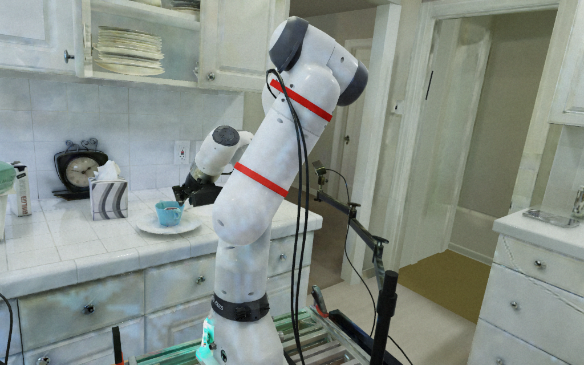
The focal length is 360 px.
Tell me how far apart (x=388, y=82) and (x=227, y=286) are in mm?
2133

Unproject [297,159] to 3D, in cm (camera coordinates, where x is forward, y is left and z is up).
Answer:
(67.2, -1.0, 4.3)

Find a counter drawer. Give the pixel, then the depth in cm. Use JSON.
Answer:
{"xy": [72, 316], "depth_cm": 97.5}

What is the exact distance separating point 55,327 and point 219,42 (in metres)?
1.06

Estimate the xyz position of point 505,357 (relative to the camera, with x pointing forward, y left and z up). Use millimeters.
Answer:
(1730, -1019, -839)

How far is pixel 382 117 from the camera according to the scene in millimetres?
2543

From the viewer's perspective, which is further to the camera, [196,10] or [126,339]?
[196,10]

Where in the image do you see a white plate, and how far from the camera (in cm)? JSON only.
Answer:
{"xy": [194, 220], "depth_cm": 127.2}

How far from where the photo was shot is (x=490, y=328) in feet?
5.80

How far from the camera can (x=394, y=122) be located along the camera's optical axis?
8.774ft

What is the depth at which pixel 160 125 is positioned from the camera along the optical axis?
160.9 cm

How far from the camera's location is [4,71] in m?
1.18

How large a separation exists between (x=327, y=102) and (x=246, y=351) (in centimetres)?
49.3

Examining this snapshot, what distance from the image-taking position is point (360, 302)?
259.6cm

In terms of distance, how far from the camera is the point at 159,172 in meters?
1.66

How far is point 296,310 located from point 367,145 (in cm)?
208.2

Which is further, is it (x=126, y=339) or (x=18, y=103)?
(x=18, y=103)

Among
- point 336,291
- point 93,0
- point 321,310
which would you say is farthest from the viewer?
point 336,291

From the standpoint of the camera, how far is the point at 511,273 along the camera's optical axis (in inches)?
65.90

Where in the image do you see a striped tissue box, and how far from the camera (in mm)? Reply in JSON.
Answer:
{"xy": [112, 193], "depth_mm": 1240}
